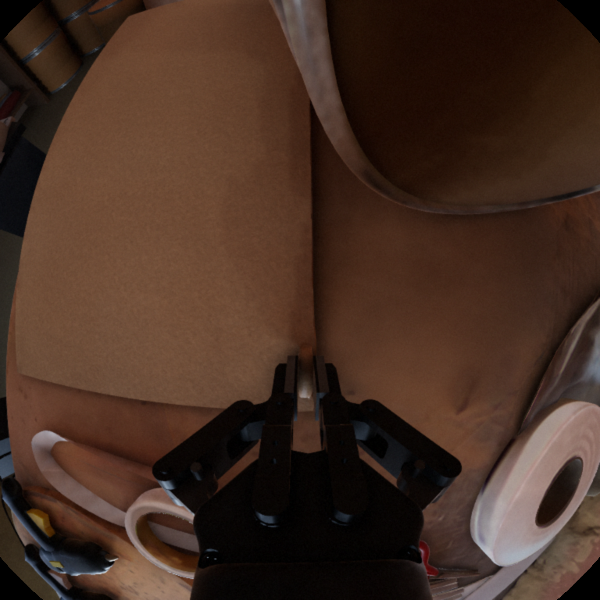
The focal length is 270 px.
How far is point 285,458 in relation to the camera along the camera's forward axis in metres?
0.091

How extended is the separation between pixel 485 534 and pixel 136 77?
613 millimetres

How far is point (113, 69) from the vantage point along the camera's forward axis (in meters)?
0.196

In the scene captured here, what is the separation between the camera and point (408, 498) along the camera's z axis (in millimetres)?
76

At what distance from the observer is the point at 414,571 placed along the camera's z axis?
41 millimetres

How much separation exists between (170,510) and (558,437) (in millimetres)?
344

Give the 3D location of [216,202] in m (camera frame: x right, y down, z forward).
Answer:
(-0.062, -0.072, 0.187)

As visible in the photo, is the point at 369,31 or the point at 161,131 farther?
the point at 161,131

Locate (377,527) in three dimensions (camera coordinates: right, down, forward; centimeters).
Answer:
(2.6, 7.7, 6.6)

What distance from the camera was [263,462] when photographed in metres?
0.088

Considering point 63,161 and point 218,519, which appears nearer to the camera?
point 218,519

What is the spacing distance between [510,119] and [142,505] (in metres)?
0.333

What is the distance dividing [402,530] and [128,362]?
20.1 centimetres

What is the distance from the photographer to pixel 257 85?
198mm

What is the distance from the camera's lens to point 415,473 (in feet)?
0.290

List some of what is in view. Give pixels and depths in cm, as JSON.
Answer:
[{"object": "large white tape roll", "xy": [566, 447], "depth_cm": 14.7}, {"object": "red handled scissors", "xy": [423, 547], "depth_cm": 16.9}, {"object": "small white tape roll", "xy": [151, 532], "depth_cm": 16.4}]

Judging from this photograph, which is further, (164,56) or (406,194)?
(164,56)

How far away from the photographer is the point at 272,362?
179 mm
